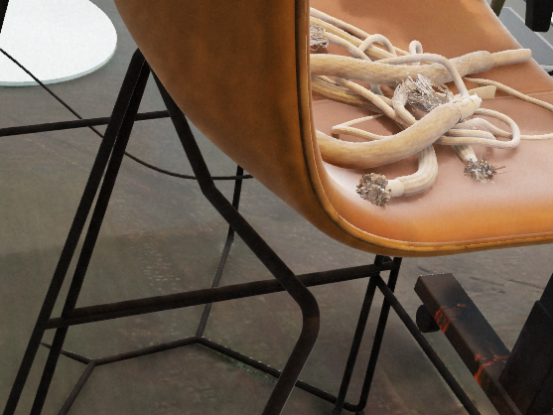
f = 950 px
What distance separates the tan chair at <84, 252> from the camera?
Depth: 41.0 inches.
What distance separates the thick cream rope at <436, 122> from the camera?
Depth: 27.0 inches.
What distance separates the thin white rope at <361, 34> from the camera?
Depth: 34.2 inches.
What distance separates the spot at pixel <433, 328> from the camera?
Depth: 64.9 inches.
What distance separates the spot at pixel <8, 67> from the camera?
Depth: 82.0 inches.
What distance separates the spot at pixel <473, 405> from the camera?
Depth: 44.0 inches.
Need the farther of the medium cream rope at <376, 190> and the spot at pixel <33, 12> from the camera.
The spot at pixel <33, 12> is deeper.
